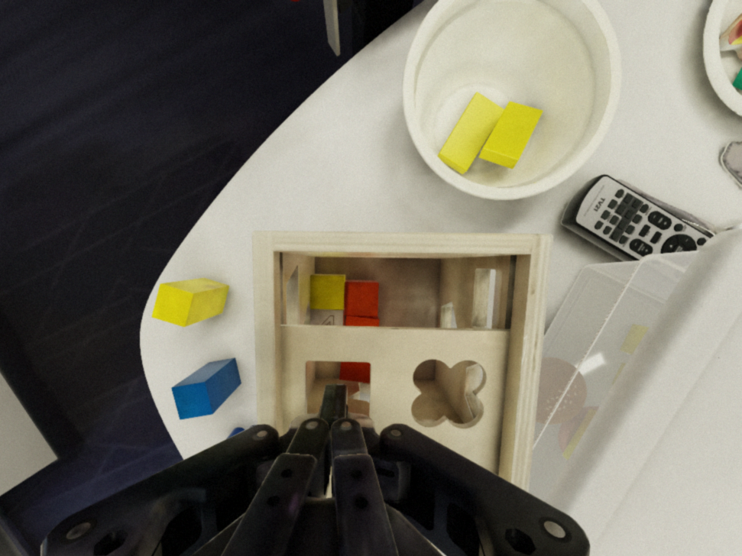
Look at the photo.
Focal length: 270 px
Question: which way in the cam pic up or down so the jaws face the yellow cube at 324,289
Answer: up

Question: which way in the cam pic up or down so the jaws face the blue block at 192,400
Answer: down

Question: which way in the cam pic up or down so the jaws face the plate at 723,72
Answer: up

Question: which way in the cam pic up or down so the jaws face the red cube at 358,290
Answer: up

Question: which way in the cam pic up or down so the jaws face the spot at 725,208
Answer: up

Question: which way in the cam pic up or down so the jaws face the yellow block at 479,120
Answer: up

